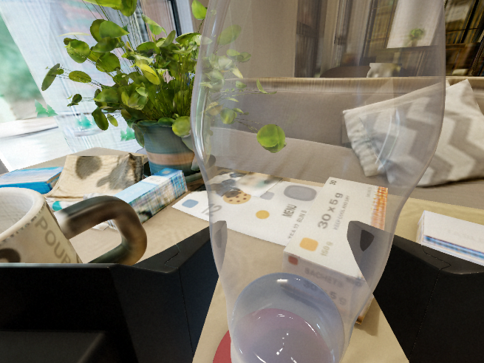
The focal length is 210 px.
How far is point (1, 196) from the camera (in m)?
0.130
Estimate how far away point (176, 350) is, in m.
0.060
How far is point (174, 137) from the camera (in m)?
0.371
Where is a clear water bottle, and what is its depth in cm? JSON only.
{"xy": [301, 64], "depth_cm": 3.2}
